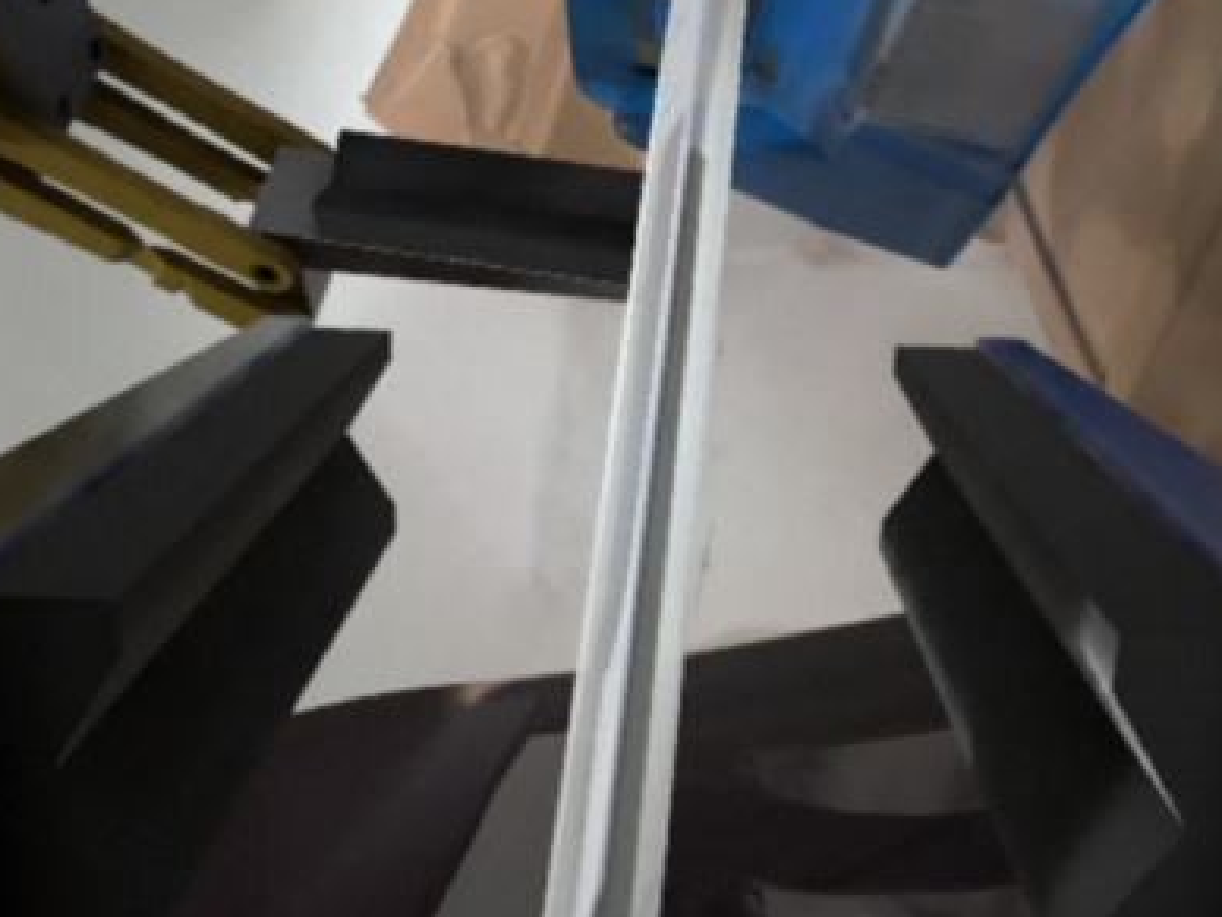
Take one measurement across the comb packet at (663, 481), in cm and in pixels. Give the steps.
Actual size ~ 1.0 cm
Opposite edges: (604, 473), (698, 486)
Size in pixels = sqrt((698 - 604)**2 + (486 - 473)**2) = 95 px
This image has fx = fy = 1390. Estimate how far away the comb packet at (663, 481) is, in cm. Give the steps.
Depth = focal length * actual size / size in pixels = 1390 * 1.0 / 95 = 14.6 cm
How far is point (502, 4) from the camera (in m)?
0.65
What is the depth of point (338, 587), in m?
0.11
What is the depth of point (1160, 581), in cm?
7.1
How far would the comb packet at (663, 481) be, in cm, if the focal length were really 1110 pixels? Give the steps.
Depth = focal length * actual size / size in pixels = 1110 * 1.0 / 95 = 11.7 cm
